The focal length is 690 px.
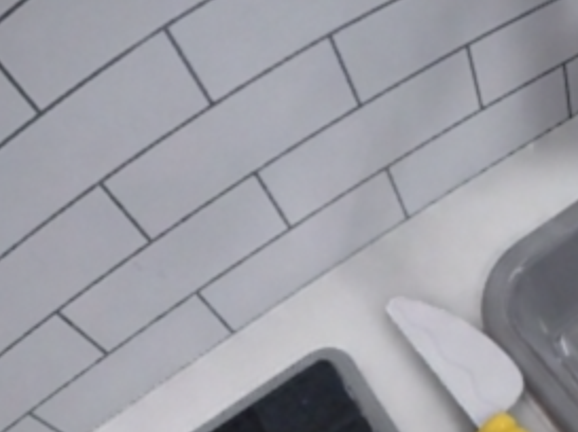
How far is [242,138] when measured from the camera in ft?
0.866

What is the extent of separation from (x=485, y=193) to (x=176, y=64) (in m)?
0.161

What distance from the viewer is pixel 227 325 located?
1.052 ft

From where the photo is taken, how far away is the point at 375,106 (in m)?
0.280

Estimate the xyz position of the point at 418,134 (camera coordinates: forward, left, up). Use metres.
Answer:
(0.298, -0.055, 0.036)

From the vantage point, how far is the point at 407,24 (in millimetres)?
261

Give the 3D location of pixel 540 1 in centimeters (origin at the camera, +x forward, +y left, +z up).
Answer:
(27.6, -10.4, 9.6)

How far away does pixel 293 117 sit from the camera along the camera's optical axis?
0.877 ft

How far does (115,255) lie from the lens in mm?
271

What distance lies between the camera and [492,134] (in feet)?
1.034

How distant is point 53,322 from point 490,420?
7.05 inches

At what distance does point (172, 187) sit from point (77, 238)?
0.136ft

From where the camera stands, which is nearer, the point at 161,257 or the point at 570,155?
the point at 161,257

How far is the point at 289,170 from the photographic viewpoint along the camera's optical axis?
0.282m

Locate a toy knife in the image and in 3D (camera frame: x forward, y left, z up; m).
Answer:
[477, 384], at (0.253, -0.072, -0.064)

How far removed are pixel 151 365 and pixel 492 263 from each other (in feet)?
0.534
